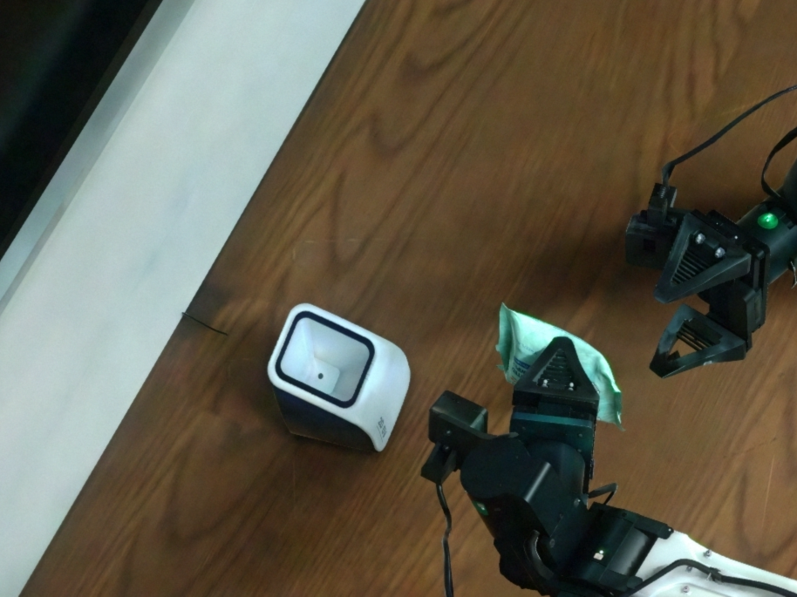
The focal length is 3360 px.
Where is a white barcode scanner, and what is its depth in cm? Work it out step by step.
Pixel: (341, 381)
Edges: (313, 438), (359, 326)
Size in pixels = sqrt((359 - 313)^2 + (438 - 326)^2) = 121 px
Real size ≈ 10.9 cm
Distance = focal length * real size / size in pixels = 3360 * 10.9 / 121 = 302.7 cm
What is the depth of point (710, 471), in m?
3.006
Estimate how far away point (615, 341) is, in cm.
307.7
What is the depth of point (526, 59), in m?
3.243
